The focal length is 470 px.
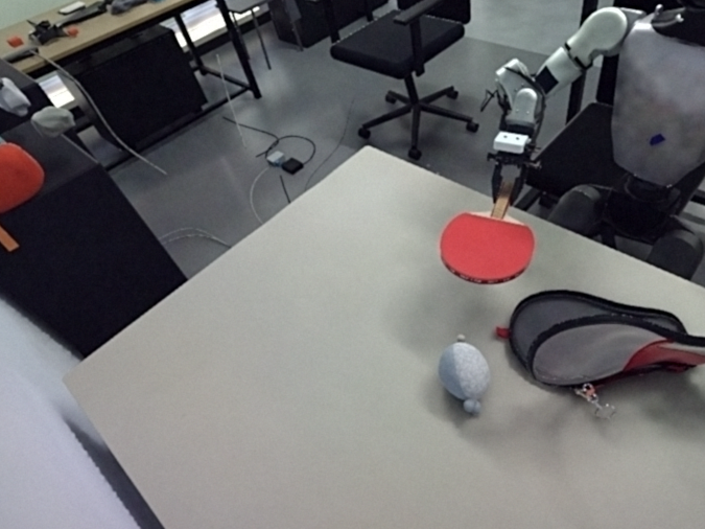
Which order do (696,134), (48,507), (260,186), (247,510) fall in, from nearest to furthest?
1. (48,507)
2. (247,510)
3. (696,134)
4. (260,186)

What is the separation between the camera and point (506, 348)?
2.450ft

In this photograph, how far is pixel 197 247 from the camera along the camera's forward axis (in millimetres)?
2271

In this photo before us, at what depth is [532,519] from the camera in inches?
23.07

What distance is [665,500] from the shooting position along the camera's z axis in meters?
0.560

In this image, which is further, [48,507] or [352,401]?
[352,401]

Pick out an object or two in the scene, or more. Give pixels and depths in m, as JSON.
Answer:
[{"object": "red table tennis paddle", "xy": [488, 258], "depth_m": 0.711}, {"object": "black table tennis paddle case", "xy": [585, 348], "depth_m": 0.590}]

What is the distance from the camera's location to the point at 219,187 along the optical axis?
2550 mm

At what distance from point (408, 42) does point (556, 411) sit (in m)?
1.919

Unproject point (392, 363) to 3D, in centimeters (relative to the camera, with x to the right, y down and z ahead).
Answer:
(6.9, 16.3, 77.8)

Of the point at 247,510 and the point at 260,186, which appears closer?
the point at 247,510

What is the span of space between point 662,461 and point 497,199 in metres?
0.468

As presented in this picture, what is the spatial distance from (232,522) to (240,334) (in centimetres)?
31.3

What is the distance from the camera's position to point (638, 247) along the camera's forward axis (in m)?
1.724

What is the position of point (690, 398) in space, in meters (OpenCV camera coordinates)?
(0.489, 0.194, 0.628)

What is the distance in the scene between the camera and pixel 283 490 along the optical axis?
68.7 centimetres

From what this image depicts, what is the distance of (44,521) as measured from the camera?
0.520 meters

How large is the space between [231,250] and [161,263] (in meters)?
0.819
